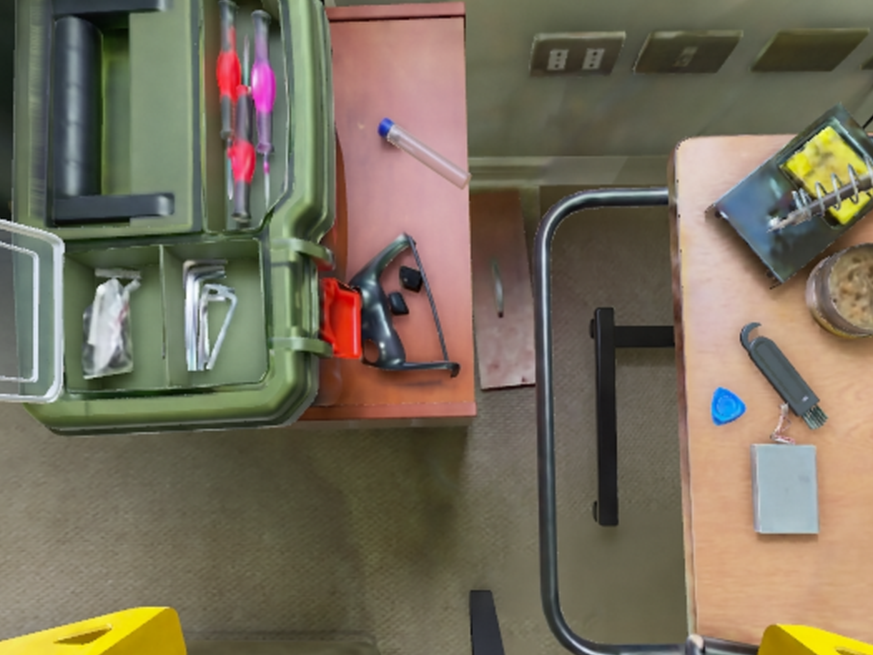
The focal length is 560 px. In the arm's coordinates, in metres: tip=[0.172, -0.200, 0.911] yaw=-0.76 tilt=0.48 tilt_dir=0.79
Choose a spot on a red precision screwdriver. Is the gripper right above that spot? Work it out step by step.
Red precision screwdriver: at (241, 172)
Where the gripper would land: (460, 452)
Error right in the image: about -0.146 m
Error up in the image: about 0.202 m
Image right, in the arm's axes = (cos(yaw), sin(yaw)) = (cos(-0.76), sin(-0.76)) = (0.725, -0.689)
Image up, in the arm's axes = (-sin(yaw), cos(yaw)) = (0.689, 0.725)
Move = error right * image right + error up * image up = -0.146 * (0.725, -0.689) + 0.202 * (0.689, 0.725) = (0.033, 0.247) m
New position = tip + move = (0.172, -0.200) + (0.033, 0.247) = (0.205, 0.047) m
Length of the move = sqrt(0.033^2 + 0.247^2) = 0.249 m
Lined up (within 0.02 m)? 0.249 >= 0.02, so no
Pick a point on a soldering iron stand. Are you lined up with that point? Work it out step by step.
Soldering iron stand: at (780, 198)
Where the gripper would land: (460, 452)
Error right in the image: about 0.218 m
Error up in the image: about 0.199 m
Image right, in the arm's axes = (cos(yaw), sin(yaw)) = (cos(-0.76), sin(-0.76)) = (0.725, -0.689)
Image up, in the arm's axes = (-sin(yaw), cos(yaw)) = (0.689, 0.725)
Move = error right * image right + error up * image up = 0.218 * (0.725, -0.689) + 0.199 * (0.689, 0.725) = (0.295, -0.006) m
New position = tip + move = (0.172, -0.200) + (0.295, -0.006) = (0.467, -0.206) m
Length of the move = sqrt(0.295^2 + (-0.006)^2) = 0.295 m
Lined up (within 0.02 m)? 0.295 >= 0.02, so no
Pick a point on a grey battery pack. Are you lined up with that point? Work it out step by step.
Grey battery pack: at (787, 501)
Where the gripper would land: (460, 452)
Error right in the image: about 0.221 m
Error up in the image: about -0.009 m
Image right, in the arm's axes = (cos(yaw), sin(yaw)) = (cos(-0.76), sin(-0.76)) = (0.725, -0.689)
Image up, in the arm's axes = (-sin(yaw), cos(yaw)) = (0.689, 0.725)
Move = error right * image right + error up * image up = 0.221 * (0.725, -0.689) + (-0.009) * (0.689, 0.725) = (0.154, -0.159) m
New position = tip + move = (0.172, -0.200) + (0.154, -0.159) = (0.326, -0.359) m
Length of the move = sqrt(0.154^2 + (-0.159)^2) = 0.221 m
Lined up (within 0.02 m)? 0.221 >= 0.02, so no
